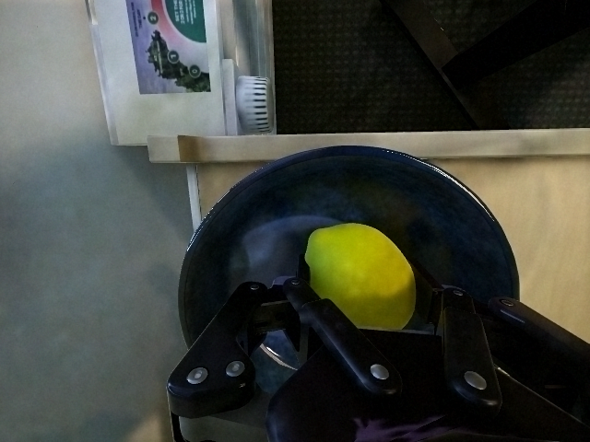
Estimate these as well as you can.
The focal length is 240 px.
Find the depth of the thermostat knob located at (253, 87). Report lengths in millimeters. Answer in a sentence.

The thermostat knob located at (253, 87) has a depth from the camera of 262 millimeters.

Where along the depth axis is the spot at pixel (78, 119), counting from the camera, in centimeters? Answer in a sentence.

The spot at pixel (78, 119) lies at roughly 23.4 centimeters from the camera.

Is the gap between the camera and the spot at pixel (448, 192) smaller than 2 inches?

no

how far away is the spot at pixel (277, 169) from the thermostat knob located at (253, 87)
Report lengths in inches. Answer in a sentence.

As the crow flies, the thermostat knob located at (253, 87) to the spot at pixel (277, 169) is 7.4 inches.

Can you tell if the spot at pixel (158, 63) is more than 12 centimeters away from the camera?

yes

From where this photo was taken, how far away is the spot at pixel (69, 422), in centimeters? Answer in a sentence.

Relative to the camera, the spot at pixel (69, 422) sits at a depth of 22.5 centimeters.

